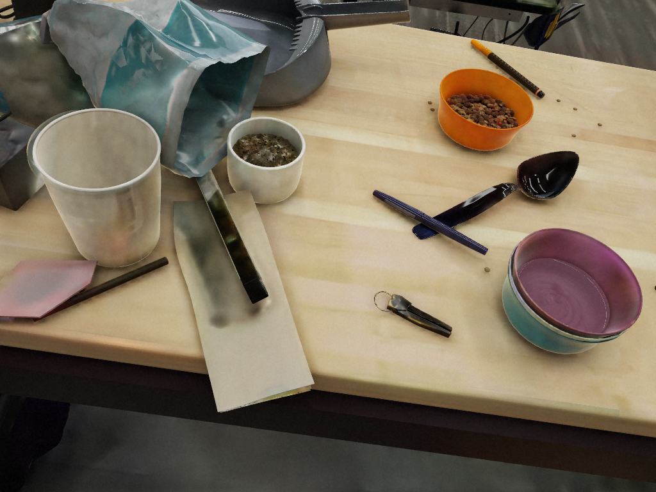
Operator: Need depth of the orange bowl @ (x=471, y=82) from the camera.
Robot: Around 750 mm
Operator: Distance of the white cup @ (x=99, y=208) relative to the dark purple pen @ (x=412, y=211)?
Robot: Around 318 mm
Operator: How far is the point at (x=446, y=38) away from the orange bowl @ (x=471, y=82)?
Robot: Around 159 mm
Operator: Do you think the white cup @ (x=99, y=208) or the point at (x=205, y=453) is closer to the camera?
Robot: The white cup @ (x=99, y=208)
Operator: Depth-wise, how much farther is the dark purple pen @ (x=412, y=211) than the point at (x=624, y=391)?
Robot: Around 86 mm
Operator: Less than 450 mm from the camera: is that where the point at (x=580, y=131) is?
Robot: No
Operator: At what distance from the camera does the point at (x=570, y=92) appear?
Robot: Around 826 mm
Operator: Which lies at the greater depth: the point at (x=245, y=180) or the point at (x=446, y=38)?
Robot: The point at (x=446, y=38)
